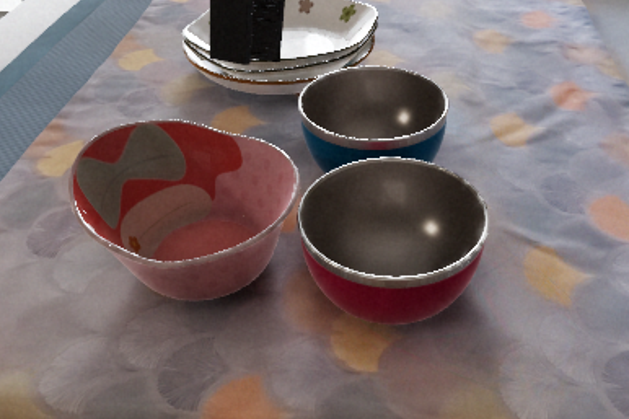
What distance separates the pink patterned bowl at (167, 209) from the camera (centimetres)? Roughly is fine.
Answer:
45
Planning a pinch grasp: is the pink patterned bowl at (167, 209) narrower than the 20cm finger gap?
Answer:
yes
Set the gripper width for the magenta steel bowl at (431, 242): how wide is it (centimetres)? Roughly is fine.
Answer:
12
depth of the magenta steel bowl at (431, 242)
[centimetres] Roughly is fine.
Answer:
44
